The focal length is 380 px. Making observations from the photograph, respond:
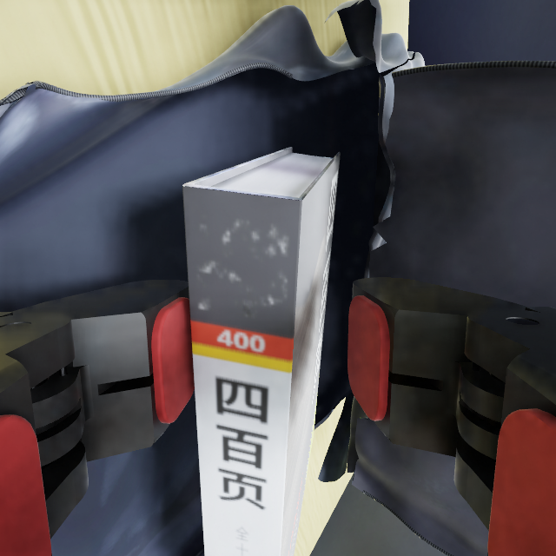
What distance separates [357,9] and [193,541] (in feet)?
1.126

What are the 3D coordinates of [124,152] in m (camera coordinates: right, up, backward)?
(-0.063, 0.052, -0.157)

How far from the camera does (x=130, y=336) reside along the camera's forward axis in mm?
97

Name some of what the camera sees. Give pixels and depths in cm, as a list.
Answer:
- grey white book (250, 263): 10.4 cm

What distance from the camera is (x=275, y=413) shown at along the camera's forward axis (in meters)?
0.122

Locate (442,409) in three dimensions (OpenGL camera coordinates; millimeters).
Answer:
(42, -34, -97)

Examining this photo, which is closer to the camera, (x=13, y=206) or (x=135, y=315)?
(x=135, y=315)

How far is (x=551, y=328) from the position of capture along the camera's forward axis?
7.6 centimetres

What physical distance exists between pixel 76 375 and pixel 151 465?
0.160 m

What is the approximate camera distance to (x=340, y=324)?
0.394 m

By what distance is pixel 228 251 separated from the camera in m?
0.104

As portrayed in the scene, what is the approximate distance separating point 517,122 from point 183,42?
14.3cm

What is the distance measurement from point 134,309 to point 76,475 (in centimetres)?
3.9

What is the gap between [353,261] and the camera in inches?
14.90

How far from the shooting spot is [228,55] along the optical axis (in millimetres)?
164

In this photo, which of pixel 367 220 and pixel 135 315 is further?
pixel 367 220

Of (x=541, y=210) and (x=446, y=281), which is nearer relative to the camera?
(x=541, y=210)

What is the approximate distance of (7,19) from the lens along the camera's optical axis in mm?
120
